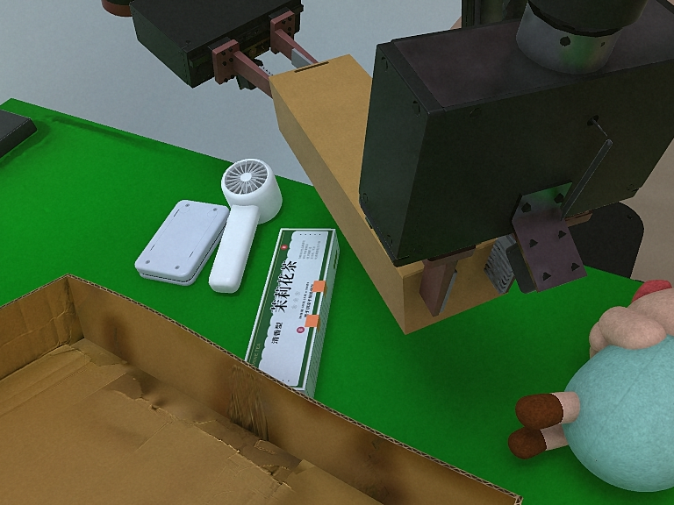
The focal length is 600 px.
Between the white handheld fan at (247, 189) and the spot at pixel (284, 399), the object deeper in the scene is the white handheld fan at (247, 189).
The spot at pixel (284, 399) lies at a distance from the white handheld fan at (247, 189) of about 26 centimeters.
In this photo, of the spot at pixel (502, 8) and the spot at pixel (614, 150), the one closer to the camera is the spot at pixel (614, 150).
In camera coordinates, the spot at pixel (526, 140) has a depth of 23 centimeters.
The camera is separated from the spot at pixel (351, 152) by 44 centimeters.
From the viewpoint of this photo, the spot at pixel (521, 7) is 89 centimeters away.
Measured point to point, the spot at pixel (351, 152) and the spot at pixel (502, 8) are 57 centimeters apart.
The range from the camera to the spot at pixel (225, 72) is 57 centimeters.
